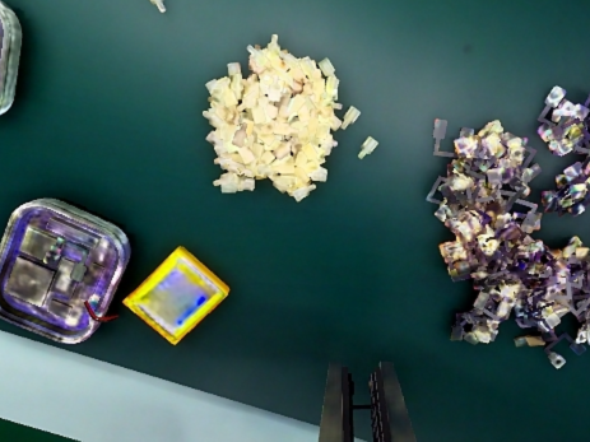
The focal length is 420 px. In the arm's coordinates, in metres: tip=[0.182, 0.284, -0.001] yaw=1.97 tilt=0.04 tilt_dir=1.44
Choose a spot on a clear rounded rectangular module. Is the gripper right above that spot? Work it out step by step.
Clear rounded rectangular module: at (57, 305)
Spot straight below the gripper: (355, 345)
Error right in the picture ≈ -0.112 m
Error up in the picture ≈ 0.025 m
Picture right, in the arm's axes = (cos(yaw), sin(yaw)) = (cos(1.97), sin(1.97)) = (-0.389, 0.921)
Picture up, in the arm's axes = (-sin(yaw), cos(yaw)) = (-0.921, -0.389)
Move = error right × picture right + error up × picture up = -0.112 × (-0.389, 0.921) + 0.025 × (-0.921, -0.389) = (0.021, -0.113) m
Target = tip + move = (0.182, 0.284) + (0.021, -0.113) = (0.203, 0.171) m
Distance to move = √(0.021² + (-0.113)²) = 0.115 m
Lined up (within 0.02 m)? 0.115 ≥ 0.02, so no
